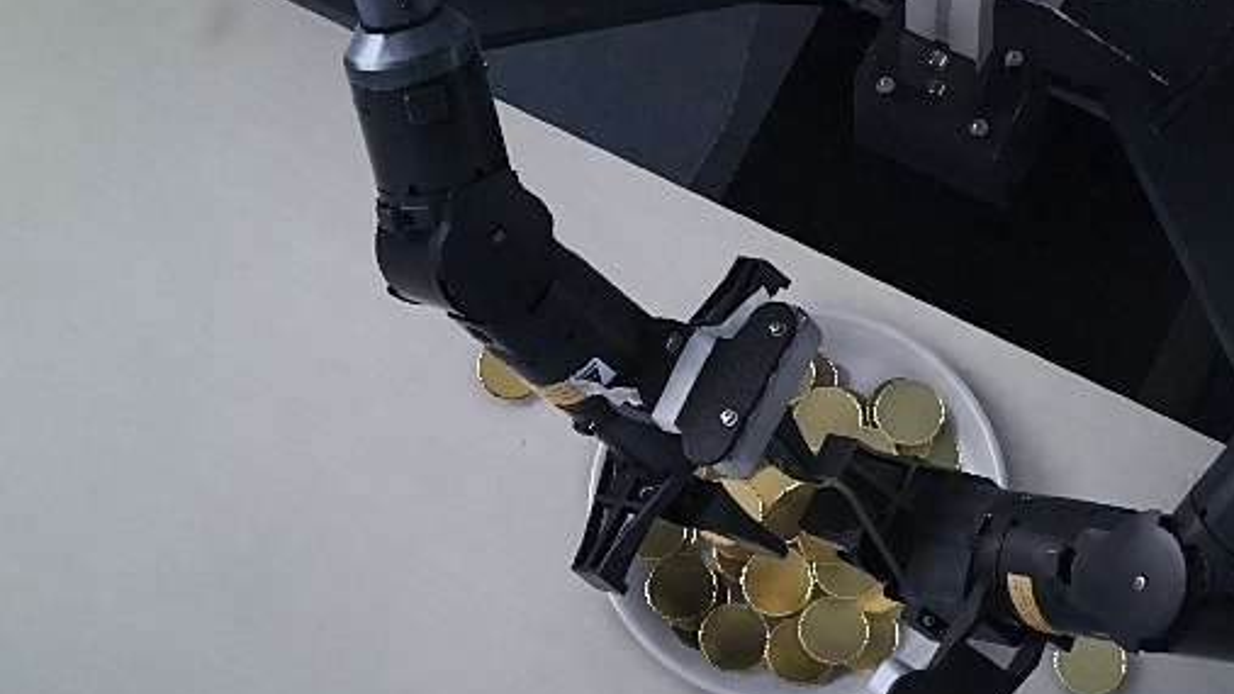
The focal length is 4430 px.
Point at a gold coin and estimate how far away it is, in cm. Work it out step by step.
Pixel: (675, 590)
Endpoints: (647, 586), (718, 586)
Size in pixels = 718 - 647 = 71 px
Actual size ≈ 3.4 cm
Distance from the camera = focal length × actual size / size in pixels = 4430 × 3.4 / 71 = 212.1 cm
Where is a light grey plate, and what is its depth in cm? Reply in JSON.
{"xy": [865, 364], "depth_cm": 215.3}
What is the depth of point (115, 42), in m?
2.213
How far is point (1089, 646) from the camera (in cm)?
210.8
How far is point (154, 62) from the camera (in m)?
2.209
